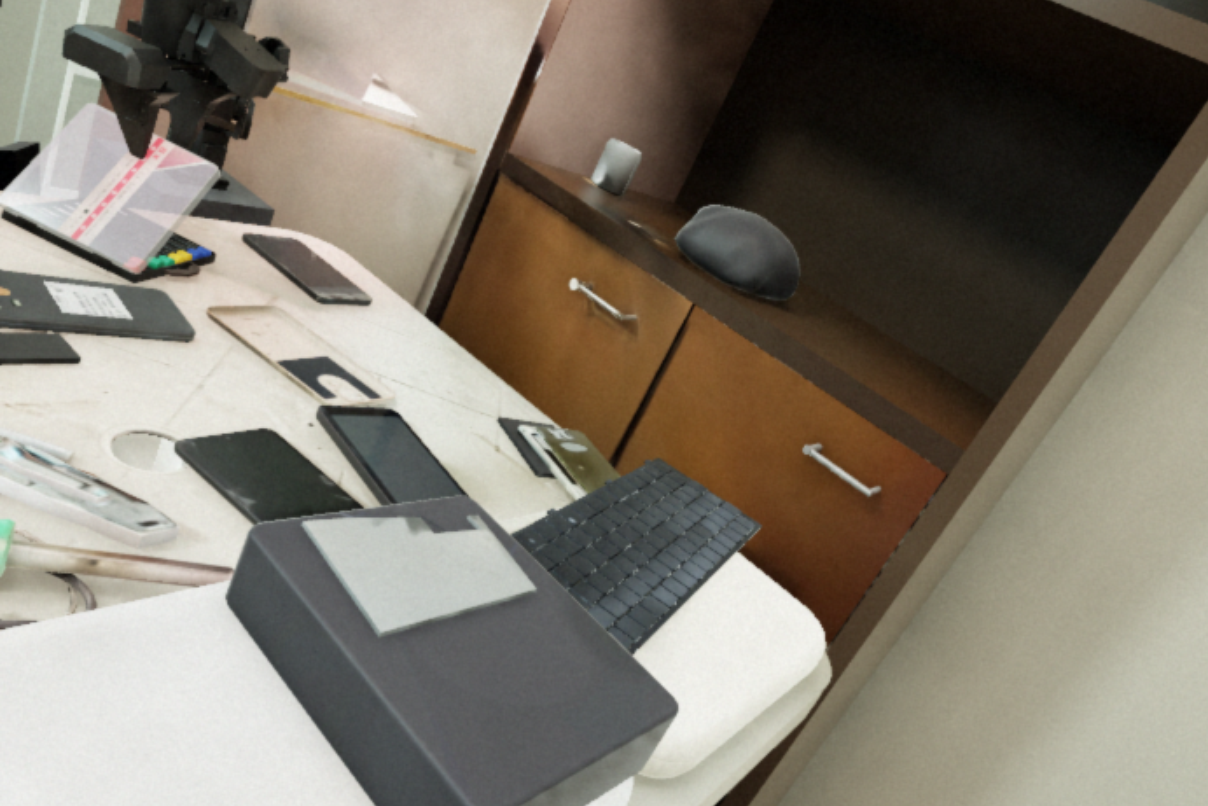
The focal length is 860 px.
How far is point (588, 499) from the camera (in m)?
0.672
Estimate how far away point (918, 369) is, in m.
1.040
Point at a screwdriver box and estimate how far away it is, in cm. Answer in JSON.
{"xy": [88, 179], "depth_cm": 72.8}
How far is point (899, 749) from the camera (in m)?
1.225
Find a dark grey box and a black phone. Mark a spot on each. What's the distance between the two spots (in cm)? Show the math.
Dark grey box: at (369, 651), depth ≈ 36.7 cm
Black phone: at (390, 441), depth ≈ 67.9 cm
Gap across the image ≈ 12.8 cm
Depth gap = 67.9 - 36.7 = 31.2 cm
Straight-line distance = √(gap across the image² + depth gap²) = √(12.8² + 31.2²) = 33.7 cm
